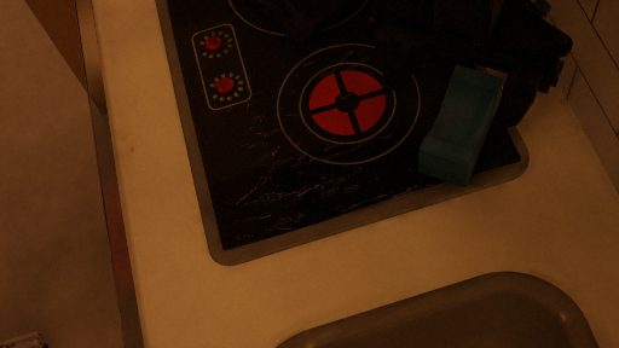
Depth-wise, the point at (357, 288) or the point at (75, 146): which comes first?
I'd say the point at (357, 288).
The point at (189, 272) is how far from the point at (357, 288)?
I'd say 9.8 cm.
So how much further back is the point at (50, 151) than the point at (538, 309), then?
Looks like 91.6 cm.
Which is at a greater distance from the camera, the point at (189, 272) or the point at (53, 167)?
The point at (53, 167), by depth.
Find the real distance, not the image one, between the point at (75, 146) and the point at (50, 151).
Around 4.6 cm, point to point.
Estimate the distance from the camera to the point at (127, 212).
45.6 cm.
The point at (127, 212) is how far from the point at (538, 309)?
It comes to 24.6 cm.
